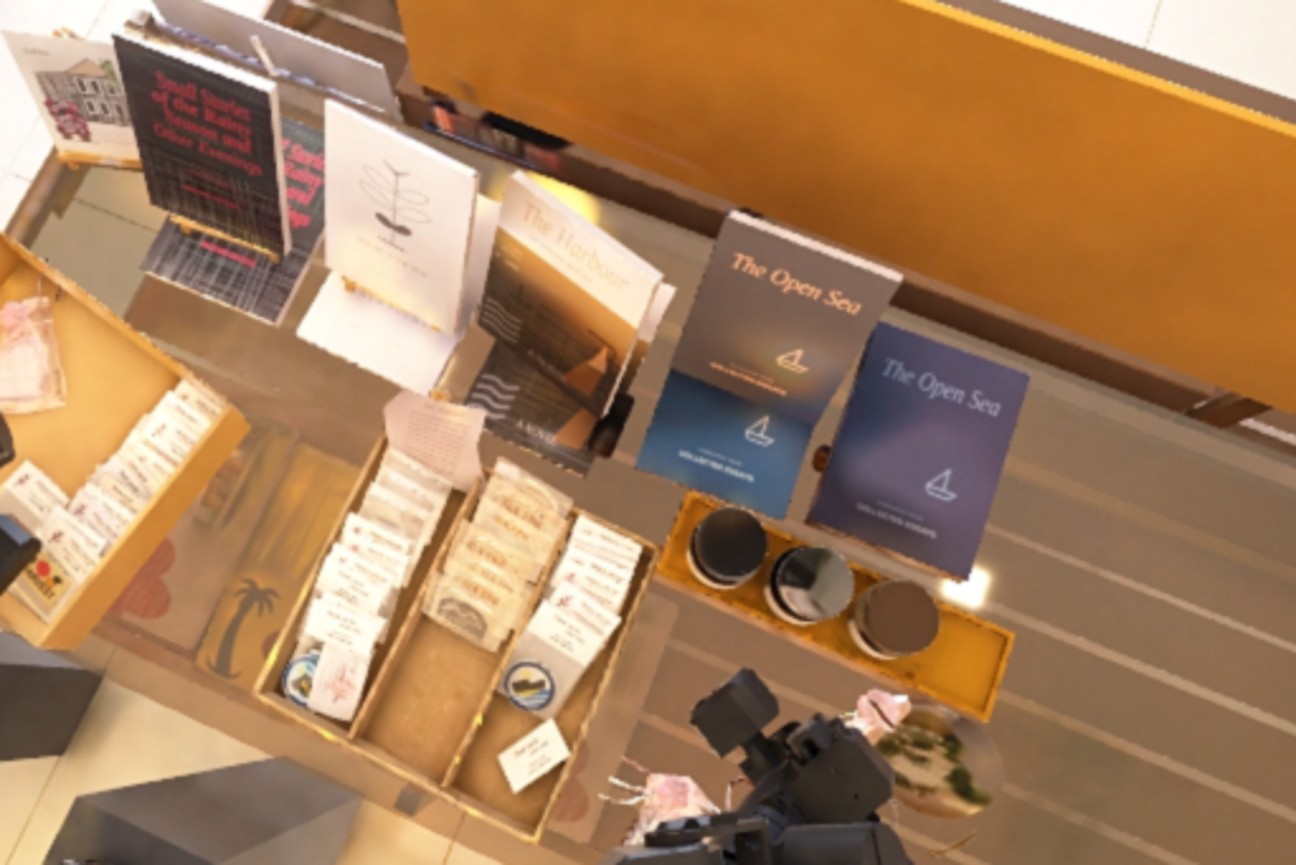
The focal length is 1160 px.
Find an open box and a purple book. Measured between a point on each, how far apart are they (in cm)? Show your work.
Open box: at (97, 386), depth ≈ 111.8 cm
Purple book: at (916, 473), depth ≈ 103.9 cm
Offset in the image plane ≈ 76.6 cm
Depth offset = 111.8 - 103.9 = 7.9 cm
Distance = √(offset in the image plane² + depth offset²) = √(76.6² + 7.9²) = 77.0 cm
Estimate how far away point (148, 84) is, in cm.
97.6
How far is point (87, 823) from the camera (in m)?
1.015
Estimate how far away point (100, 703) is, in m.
1.836
